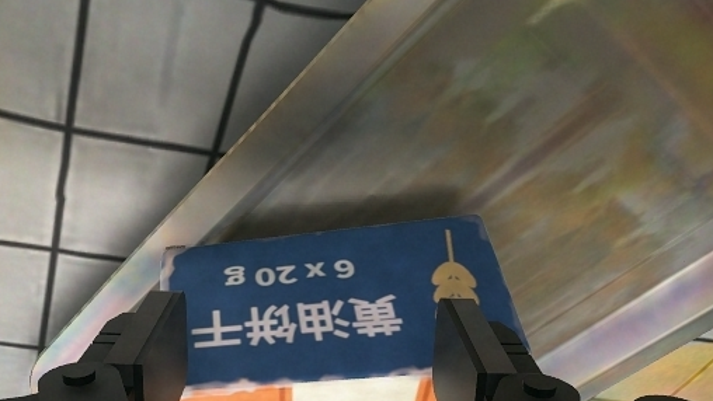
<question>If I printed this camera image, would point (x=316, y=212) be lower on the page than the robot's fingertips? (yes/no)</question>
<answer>No.</answer>
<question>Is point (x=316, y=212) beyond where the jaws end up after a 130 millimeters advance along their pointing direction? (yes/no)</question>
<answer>No.</answer>
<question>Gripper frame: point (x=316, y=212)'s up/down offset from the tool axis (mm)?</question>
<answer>Up 11 millimeters.</answer>
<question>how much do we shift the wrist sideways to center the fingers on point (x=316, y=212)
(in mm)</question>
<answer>Right 1 millimeter.</answer>
